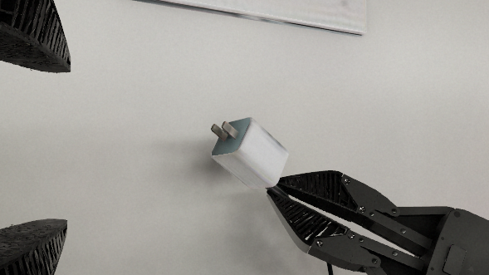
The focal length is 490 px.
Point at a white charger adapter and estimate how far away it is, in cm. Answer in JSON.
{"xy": [251, 142], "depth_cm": 36.6}
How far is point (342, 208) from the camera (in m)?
0.380
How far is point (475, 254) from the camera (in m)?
0.345
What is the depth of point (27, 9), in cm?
14.8
